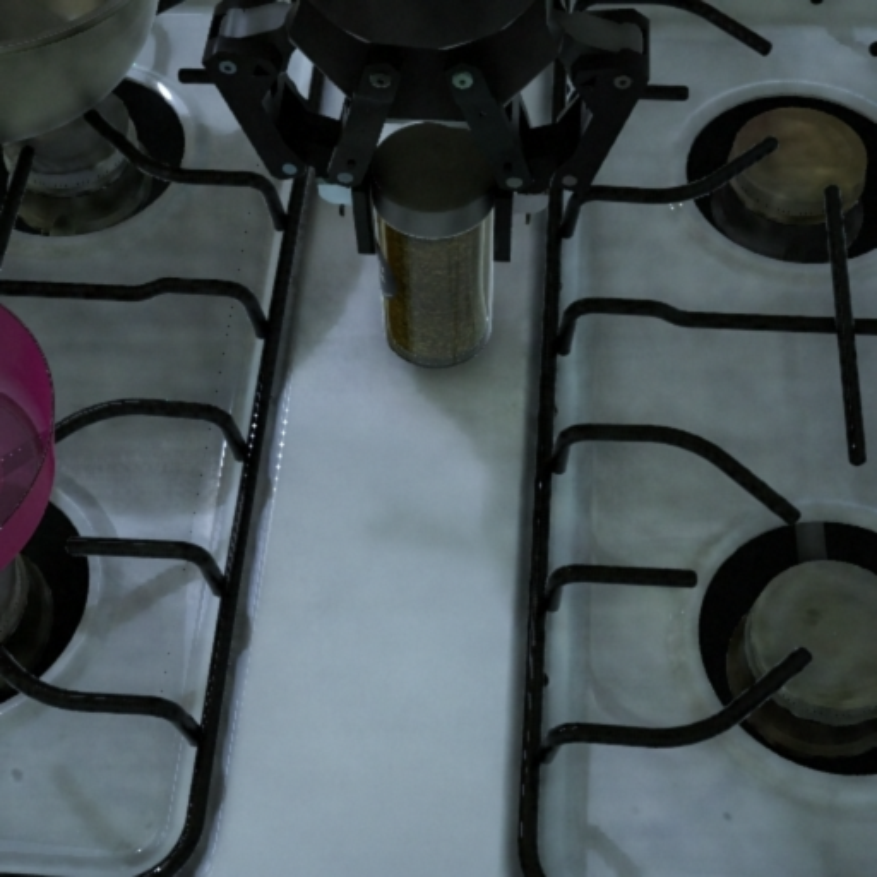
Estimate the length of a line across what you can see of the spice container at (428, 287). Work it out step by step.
Physical size ≈ 4.2 cm
Edge pixels: (380, 287), (492, 287)
Size in the image = 492 - 380 = 112 px
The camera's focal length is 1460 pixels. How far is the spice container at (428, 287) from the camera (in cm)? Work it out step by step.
Depth = focal length · physical size / size in the image = 1460 · 4.2 / 112 = 54.8 cm
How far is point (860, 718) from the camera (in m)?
0.518
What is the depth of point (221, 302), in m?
0.635
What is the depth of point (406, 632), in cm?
52.2
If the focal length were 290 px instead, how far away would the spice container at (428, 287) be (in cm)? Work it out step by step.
Depth = focal length · physical size / size in the image = 290 · 4.2 / 112 = 10.9 cm
